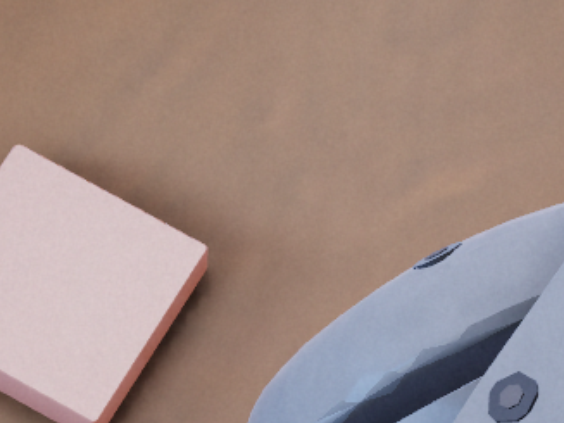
Find the depth of pixel (x=380, y=399). Tell me briefly. Approximately 0.45 m.
Find the depth of pixel (x=368, y=353). Tell me briefly. Approximately 0.45 m.
Find the depth of pixel (x=506, y=228). Tell me briefly. Approximately 0.45 m.
Find the depth of pixel (x=294, y=422). Tell me briefly. Approximately 0.45 m.
Find the depth of pixel (x=361, y=394). Tell me briefly. Approximately 0.45 m.
Find the depth of pixel (x=520, y=311). Tell me briefly. Approximately 0.44 m.
Could you estimate how far pixel (x=107, y=391) is from the camera? Tell me briefly. Somewhere near 0.80 m.
